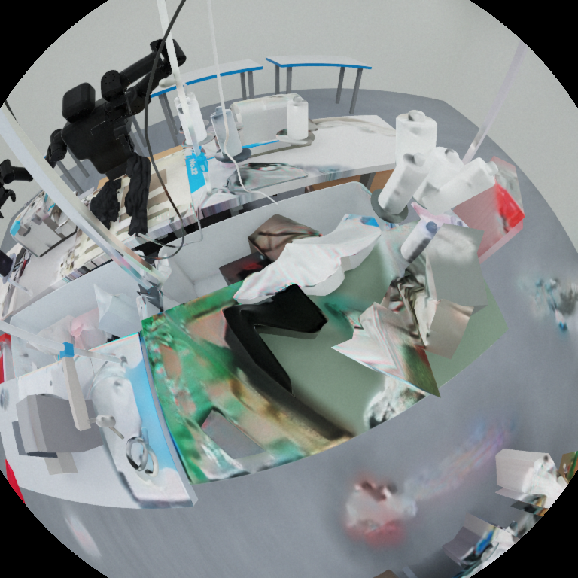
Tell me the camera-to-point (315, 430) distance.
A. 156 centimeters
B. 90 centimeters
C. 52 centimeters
C. 52 centimeters
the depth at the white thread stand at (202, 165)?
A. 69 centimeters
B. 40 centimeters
A. 69 centimeters
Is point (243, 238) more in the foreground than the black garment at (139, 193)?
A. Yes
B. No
B. No
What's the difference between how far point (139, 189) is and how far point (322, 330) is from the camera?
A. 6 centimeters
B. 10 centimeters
B. 10 centimeters
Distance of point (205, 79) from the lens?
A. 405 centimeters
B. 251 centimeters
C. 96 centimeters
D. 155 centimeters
D. 155 centimeters
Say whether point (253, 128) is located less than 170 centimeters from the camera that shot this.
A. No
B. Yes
B. Yes
